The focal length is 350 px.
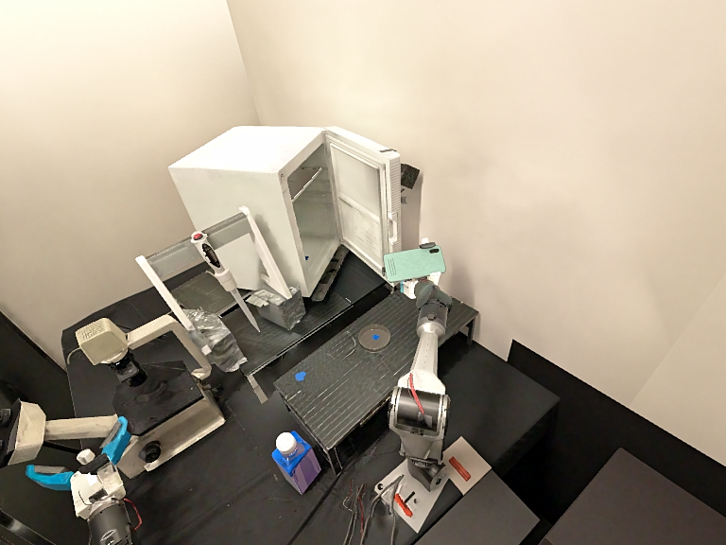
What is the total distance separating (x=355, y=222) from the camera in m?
1.193

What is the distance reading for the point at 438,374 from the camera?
110.3cm

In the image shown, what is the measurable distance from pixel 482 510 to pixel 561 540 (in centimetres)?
17.3

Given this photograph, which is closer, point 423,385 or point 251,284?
point 423,385

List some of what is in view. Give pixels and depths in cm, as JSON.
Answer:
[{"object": "beige microscope", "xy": [165, 390], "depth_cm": 94.3}, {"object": "clear petri dish lid", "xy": [376, 341], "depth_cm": 100.6}, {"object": "bottle", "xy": [303, 463], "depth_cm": 82.9}, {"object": "white pipette", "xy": [225, 278], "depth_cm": 89.0}]

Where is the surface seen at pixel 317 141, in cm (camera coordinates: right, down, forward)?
(-13.9, -39.8, 107.2)

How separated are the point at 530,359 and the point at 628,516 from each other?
0.393 metres

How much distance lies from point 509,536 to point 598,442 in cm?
39.7

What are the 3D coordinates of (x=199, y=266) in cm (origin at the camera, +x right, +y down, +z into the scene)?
(-78.3, -2.9, 169.4)

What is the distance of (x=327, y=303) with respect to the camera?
1.176 meters

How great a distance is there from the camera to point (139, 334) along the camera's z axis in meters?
0.831

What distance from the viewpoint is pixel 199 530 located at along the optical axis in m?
0.844

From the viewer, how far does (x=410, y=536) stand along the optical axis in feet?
2.605

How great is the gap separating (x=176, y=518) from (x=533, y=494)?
1.256 m

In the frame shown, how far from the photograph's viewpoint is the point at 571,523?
0.810 m

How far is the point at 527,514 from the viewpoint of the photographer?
808mm

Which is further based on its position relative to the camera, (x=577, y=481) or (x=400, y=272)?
(x=577, y=481)

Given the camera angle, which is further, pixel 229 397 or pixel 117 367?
pixel 229 397
